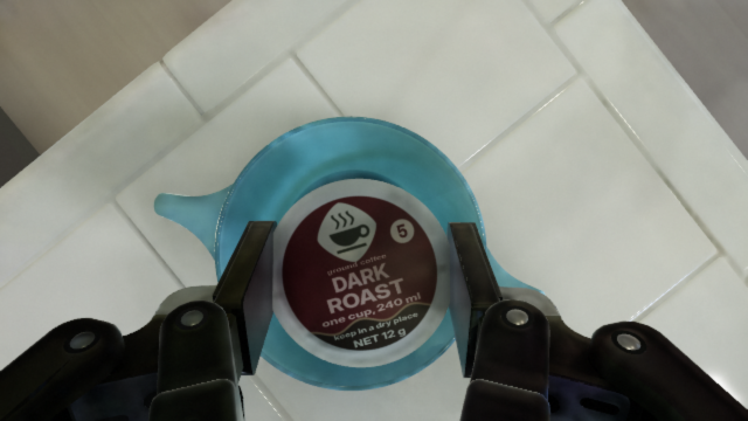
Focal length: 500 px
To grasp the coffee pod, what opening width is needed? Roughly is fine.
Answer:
0.05 m
